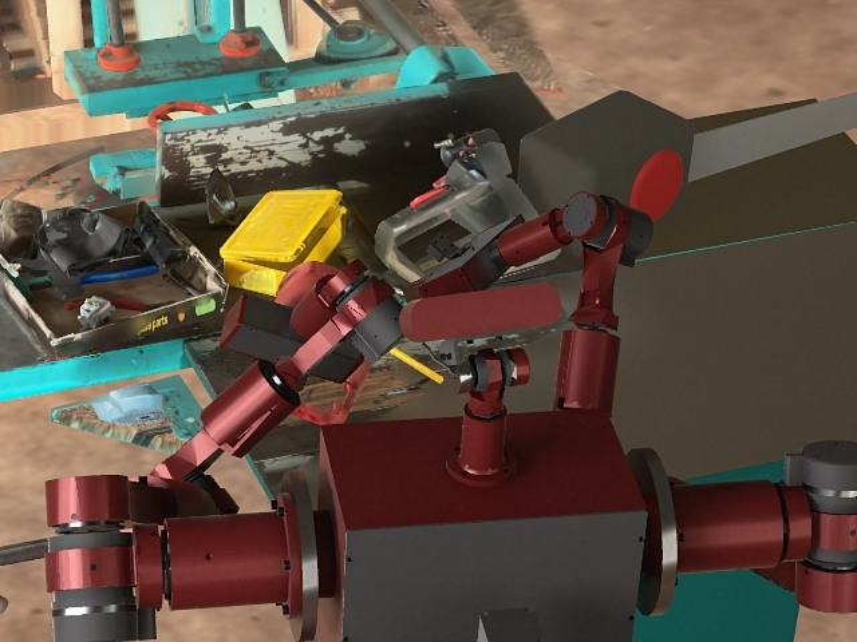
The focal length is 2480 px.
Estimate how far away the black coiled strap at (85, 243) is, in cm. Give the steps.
Physical span ≈ 13.1 cm
Edges: (41, 254), (131, 232)
Span in the image = √((131 - 41)² + (254 - 232)²) = 93 px
Distance from the camera = focal length × physical span / span in the image = 2480 × 13.1 / 93 = 349.3 cm
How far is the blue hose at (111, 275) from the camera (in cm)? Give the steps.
Physical span ≈ 10.8 cm
Edges: (80, 280), (157, 269)
Span in the image = √((157 - 80)² + (280 - 269)²) = 78 px
Distance from the camera = focal length × physical span / span in the image = 2480 × 10.8 / 78 = 343.4 cm
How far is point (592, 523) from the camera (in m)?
2.462
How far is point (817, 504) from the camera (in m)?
2.602
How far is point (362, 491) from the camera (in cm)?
246.9
